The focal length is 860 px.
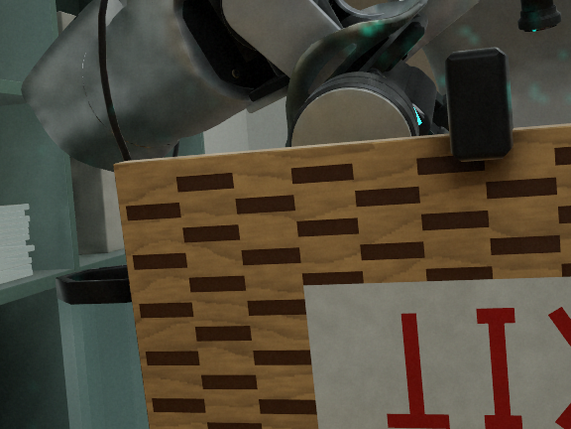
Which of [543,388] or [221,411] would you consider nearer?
[543,388]

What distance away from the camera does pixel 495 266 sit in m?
0.182

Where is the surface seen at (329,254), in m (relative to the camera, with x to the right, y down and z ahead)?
(0.010, 0.009, 0.193)

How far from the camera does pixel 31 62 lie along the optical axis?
1.274m

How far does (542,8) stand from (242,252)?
0.183m

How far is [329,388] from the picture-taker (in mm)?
198

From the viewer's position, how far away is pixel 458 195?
182 mm

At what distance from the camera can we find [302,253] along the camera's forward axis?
7.66 inches

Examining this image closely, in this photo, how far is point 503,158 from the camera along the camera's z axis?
0.584 ft

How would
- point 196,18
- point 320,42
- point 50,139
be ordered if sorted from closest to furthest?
point 320,42, point 196,18, point 50,139

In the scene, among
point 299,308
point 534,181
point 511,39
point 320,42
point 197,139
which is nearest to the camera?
point 534,181

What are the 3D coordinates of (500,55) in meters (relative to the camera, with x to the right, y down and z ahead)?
(0.042, -0.031, 0.168)

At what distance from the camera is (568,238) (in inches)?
6.97

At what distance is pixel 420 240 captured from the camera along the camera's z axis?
0.611 ft

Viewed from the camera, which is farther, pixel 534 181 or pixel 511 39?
pixel 511 39

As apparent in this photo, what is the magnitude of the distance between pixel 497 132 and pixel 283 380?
0.250 feet

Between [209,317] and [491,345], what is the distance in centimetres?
6.5

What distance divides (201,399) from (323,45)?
15.4 centimetres

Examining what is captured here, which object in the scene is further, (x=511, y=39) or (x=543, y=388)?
(x=511, y=39)

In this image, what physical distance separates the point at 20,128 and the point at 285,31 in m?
1.043

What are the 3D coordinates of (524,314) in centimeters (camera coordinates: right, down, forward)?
(5.1, 2.1, 18.2)

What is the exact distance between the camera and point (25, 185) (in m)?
1.291

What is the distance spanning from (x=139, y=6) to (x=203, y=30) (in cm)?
3.2
